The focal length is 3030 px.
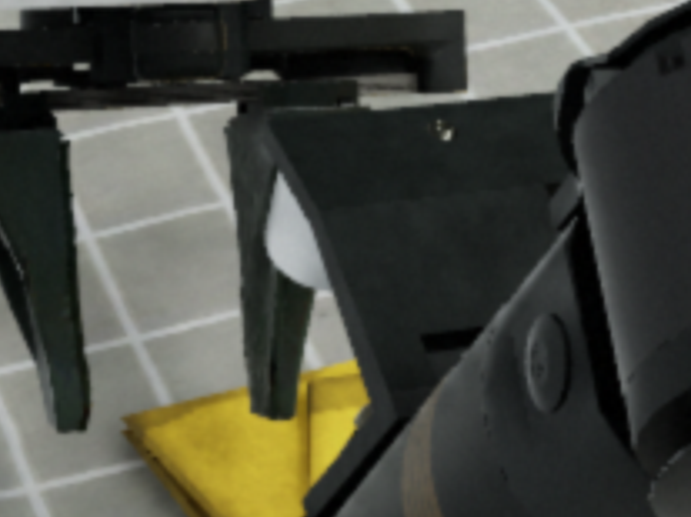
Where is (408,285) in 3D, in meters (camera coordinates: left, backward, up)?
(-0.011, -0.506, -0.004)

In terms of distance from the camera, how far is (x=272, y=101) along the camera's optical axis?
68.4 cm

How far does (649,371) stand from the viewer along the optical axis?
390 mm

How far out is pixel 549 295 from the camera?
42.8 centimetres

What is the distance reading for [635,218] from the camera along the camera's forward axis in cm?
39.6

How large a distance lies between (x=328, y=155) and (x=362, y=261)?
25 millimetres

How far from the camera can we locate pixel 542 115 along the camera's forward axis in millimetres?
543

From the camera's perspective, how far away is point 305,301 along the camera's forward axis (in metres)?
0.68

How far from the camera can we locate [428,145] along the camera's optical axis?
53.0 centimetres

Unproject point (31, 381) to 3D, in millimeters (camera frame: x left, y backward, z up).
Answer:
(78, -754, -31)

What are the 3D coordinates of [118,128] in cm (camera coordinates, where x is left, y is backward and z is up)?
(6.3, -84.4, 3.6)

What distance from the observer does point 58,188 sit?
0.66 metres

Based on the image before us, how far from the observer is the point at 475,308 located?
50.8 cm
